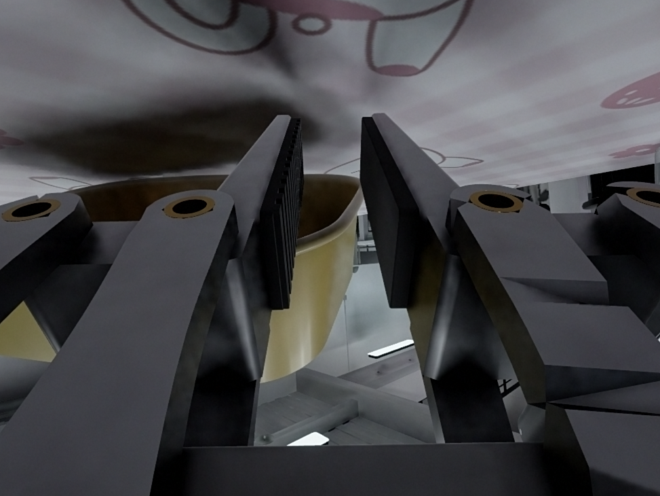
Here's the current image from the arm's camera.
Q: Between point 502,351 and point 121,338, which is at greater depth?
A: Of point 502,351 and point 121,338, the one farther from the camera is point 502,351.
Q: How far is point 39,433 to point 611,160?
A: In the real scene, point 39,433 and point 611,160 are separated by 32.5 cm, point to point.
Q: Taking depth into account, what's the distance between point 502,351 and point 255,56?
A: distance from point 502,351 to point 255,56 is roughly 9.3 cm
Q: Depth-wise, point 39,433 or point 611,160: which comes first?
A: Between point 39,433 and point 611,160, the one more in the foreground is point 39,433.
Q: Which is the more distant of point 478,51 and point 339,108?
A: Between point 478,51 and point 339,108, the one lying at greater depth is point 339,108.
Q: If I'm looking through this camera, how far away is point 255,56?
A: Looking through the camera, point 255,56 is about 9.6 cm away.
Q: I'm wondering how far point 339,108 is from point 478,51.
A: The real-world distance between point 478,51 and point 339,108 is approximately 5.1 cm.
